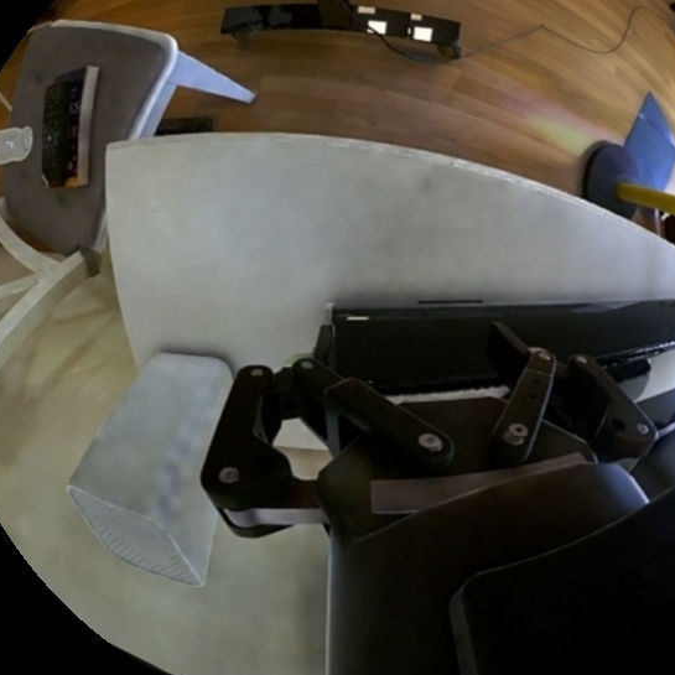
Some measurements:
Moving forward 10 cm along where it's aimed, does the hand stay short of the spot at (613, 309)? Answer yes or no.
no
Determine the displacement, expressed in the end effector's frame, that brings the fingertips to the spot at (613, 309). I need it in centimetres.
right: 24.6 cm; down: 2.1 cm; forward: 7.0 cm
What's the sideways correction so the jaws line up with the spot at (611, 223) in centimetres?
right: 25.6 cm
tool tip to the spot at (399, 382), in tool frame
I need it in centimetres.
left: 0.2 cm; down: 5.1 cm; forward: 2.2 cm
